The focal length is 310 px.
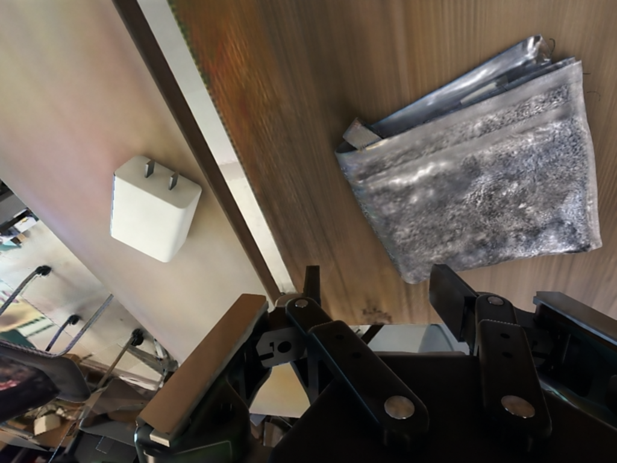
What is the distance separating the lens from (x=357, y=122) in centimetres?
23.5

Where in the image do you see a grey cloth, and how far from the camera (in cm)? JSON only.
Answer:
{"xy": [490, 198], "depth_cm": 26.1}

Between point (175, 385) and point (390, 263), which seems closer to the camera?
point (175, 385)

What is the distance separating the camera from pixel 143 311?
277 millimetres

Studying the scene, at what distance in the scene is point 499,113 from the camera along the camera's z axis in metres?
0.22

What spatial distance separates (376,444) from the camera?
0.07 meters

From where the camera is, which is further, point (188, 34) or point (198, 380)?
point (188, 34)

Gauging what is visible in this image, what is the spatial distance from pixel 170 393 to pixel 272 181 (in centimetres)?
26.1

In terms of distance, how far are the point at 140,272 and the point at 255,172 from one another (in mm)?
140

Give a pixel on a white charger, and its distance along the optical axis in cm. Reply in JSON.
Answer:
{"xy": [156, 195], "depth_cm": 15.5}

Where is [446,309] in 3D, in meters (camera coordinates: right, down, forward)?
(0.063, 0.036, 0.142)

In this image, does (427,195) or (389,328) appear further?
(389,328)

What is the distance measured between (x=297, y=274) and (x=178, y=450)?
33.7 centimetres

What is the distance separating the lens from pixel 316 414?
74 millimetres

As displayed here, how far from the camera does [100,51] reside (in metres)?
0.14

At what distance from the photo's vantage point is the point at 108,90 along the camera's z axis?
0.15m

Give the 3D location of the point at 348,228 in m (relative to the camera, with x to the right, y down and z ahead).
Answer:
(0.044, -0.004, 0.339)

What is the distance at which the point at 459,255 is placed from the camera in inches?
12.03

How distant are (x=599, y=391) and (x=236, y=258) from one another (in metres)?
0.18
